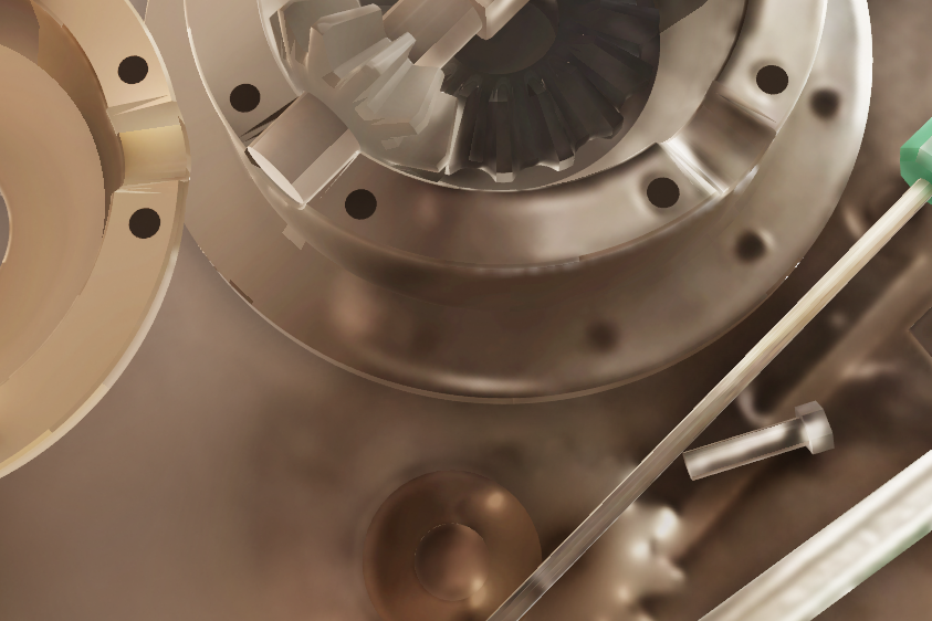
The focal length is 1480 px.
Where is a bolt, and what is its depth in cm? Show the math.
Location: (743, 446)
Edge pixels: (686, 466), (828, 423)
Size in pixels = √((828 - 686)² + (466 - 423)²) = 148 px
Real size ≈ 4.0 cm
Distance from the camera = focal length · real size / size in pixels = 1480 · 4.0 / 148 = 40.0 cm
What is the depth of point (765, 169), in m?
0.411
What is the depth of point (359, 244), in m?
0.371
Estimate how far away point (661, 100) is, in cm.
41.7
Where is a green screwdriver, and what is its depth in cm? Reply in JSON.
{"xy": [776, 339], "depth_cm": 40.4}
